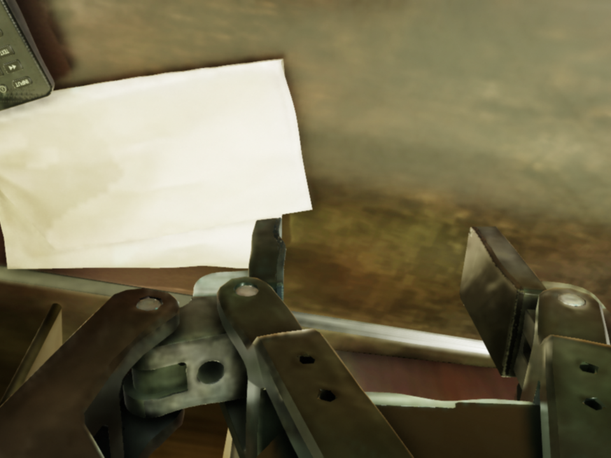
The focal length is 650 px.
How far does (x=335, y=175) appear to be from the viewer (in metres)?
0.353

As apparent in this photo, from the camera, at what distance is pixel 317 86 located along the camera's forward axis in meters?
0.326

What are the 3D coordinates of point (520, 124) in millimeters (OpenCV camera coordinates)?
(110, -54, 337)

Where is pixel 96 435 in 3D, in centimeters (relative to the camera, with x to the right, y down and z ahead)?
(-3.4, 3.3, 10.2)

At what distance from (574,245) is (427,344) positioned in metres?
0.105

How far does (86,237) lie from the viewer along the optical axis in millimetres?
370

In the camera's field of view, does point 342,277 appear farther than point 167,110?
Yes

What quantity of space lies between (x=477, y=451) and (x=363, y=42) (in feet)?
0.834

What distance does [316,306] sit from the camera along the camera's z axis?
401 millimetres

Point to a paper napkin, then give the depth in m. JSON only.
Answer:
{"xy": [144, 163], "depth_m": 0.344}

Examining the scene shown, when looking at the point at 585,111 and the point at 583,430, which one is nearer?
the point at 583,430

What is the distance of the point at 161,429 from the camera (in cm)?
12.1

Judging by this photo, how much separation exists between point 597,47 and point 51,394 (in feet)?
1.003

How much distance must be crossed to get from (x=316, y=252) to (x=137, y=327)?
0.271 meters

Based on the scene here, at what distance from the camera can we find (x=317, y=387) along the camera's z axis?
0.092 metres

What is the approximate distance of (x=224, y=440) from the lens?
0.458 m

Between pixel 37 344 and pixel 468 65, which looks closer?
pixel 468 65

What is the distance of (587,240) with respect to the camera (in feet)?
1.229
